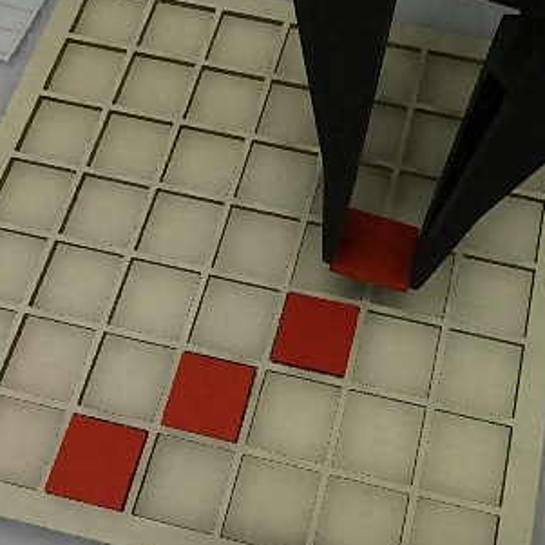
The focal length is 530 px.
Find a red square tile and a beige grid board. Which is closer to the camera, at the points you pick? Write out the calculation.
Red square tile: at (95, 478), depth ≈ 17.1 cm
Beige grid board: at (105, 187), depth ≈ 20.5 cm
Comparison: 17.1 < 20.5
Answer: red square tile
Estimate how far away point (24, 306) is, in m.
0.189
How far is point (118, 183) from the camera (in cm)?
20.6
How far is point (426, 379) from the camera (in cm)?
18.5
